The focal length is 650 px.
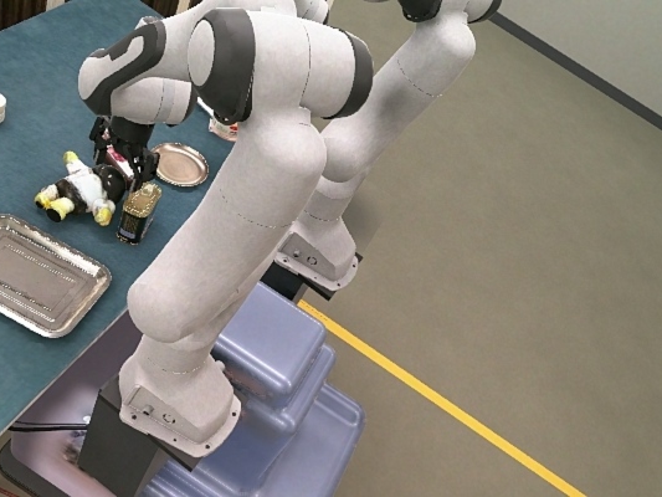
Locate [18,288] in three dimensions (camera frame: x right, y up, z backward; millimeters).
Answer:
(-564, -73, -1157)

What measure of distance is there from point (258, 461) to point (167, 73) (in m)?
0.84

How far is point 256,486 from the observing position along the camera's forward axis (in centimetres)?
145.9

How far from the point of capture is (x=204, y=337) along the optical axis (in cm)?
97.0

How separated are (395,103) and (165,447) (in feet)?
2.32

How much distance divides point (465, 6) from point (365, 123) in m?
0.26

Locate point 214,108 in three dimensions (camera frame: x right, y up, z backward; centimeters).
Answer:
(-12.6, 15.0, -69.4)

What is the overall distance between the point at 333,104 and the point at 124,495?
3.159ft

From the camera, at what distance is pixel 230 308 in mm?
966

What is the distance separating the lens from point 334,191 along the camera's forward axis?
1.32m

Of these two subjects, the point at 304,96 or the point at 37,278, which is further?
the point at 37,278

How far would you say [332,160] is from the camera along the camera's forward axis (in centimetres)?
117.8

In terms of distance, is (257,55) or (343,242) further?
(343,242)

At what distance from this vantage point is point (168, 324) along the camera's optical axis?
0.82m

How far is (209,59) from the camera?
25.75 inches

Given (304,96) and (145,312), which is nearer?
(304,96)

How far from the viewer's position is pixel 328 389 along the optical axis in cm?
169.9
